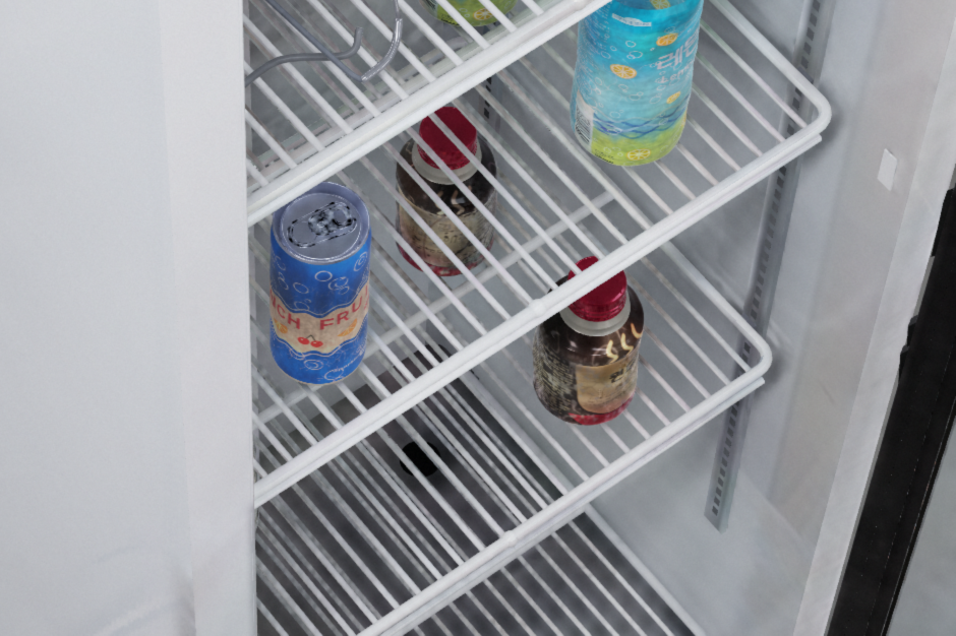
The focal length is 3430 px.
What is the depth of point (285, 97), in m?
2.337
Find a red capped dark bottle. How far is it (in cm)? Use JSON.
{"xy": [586, 360], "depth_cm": 212.1}
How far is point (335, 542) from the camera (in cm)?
266.4
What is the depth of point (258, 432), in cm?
263.1
